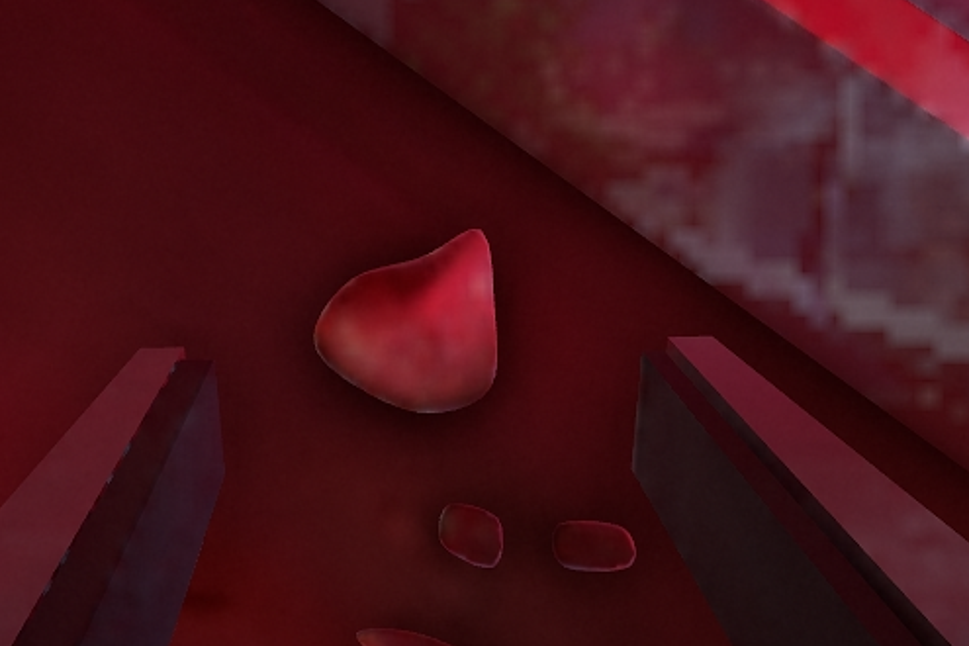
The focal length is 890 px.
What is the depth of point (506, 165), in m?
0.115
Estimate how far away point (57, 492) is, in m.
0.057
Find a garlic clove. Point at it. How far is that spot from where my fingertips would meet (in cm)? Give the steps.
Where the fingertips would meet: at (425, 412), depth ≈ 8.3 cm
Garlic clove: at (392, 325), depth ≈ 9.8 cm
Forward = object depth − fingertip depth = 9.8 − 8.3 = 1.5 cm
Right of the fingertips ≈ -0.3 cm
Down from the fingertips ≈ -0.9 cm
Total distance = √(forward² + right² + down²) = √(1.5² + (-0.3)² + (-0.9)²) = 1.8 cm
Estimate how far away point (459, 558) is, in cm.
10.8
